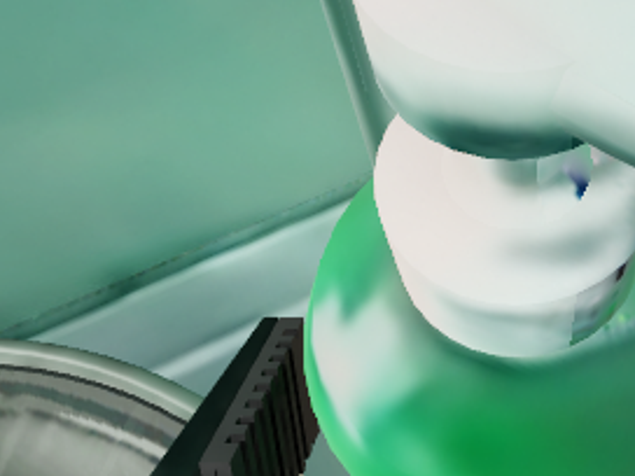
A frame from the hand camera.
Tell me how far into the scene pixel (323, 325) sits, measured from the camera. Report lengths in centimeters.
12.0 cm

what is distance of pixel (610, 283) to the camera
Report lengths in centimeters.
8.2 cm

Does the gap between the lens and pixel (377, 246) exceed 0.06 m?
Yes

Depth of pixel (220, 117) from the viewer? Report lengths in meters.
0.207 m

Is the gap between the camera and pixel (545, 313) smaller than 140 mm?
Yes

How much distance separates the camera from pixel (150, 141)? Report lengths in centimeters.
20.6 cm

